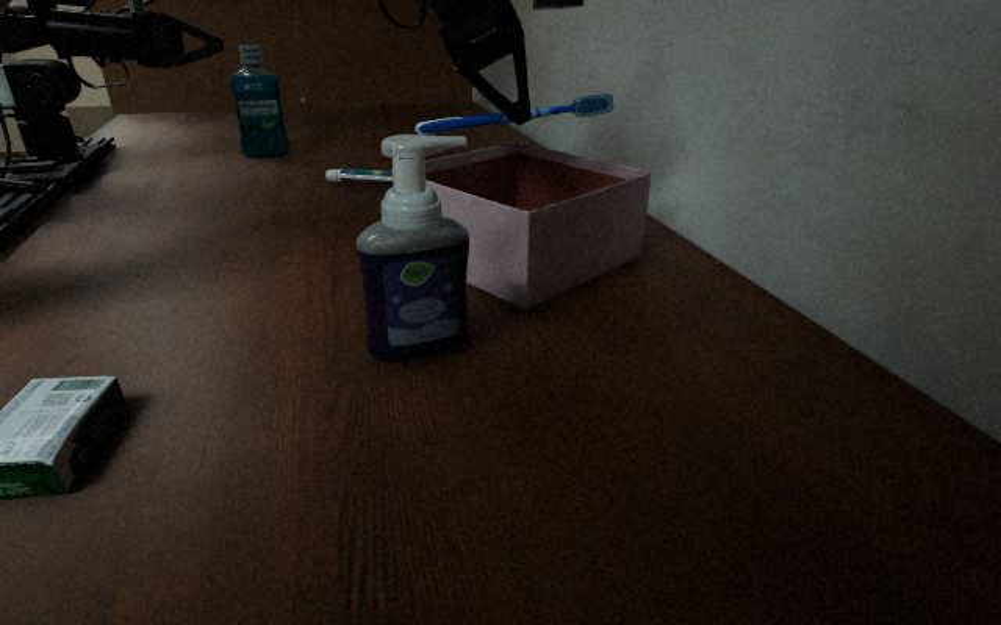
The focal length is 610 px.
The estimate for the length of the teal mouthwash bottle at (x=257, y=103) is 5 inches.
Between the teal mouthwash bottle at (x=257, y=103) and the pink open box at (x=512, y=189), the one that lies farther from the camera is the teal mouthwash bottle.
Depth comparison of the pump bottle at (x=412, y=305) and the teal toothpaste tube at (x=352, y=175): the farther is the teal toothpaste tube.
